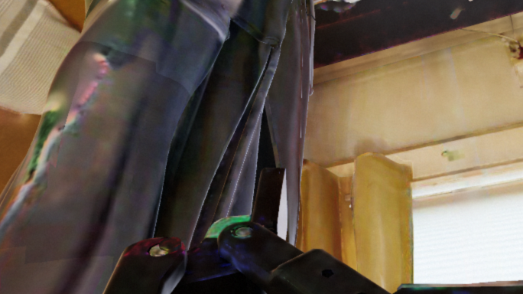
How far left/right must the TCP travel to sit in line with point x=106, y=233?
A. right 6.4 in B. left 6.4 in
B

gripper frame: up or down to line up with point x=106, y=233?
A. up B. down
B

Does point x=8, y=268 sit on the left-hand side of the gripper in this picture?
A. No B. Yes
B

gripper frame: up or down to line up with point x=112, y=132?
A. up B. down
B

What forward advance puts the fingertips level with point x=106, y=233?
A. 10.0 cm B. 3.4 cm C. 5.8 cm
A

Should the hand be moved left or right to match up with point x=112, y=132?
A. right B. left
B

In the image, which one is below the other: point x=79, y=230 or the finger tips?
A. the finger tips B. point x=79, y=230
B

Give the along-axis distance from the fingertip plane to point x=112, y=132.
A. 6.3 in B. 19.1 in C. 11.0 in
A

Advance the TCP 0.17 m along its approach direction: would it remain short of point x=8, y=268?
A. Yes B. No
B

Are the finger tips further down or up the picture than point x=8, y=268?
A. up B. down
A

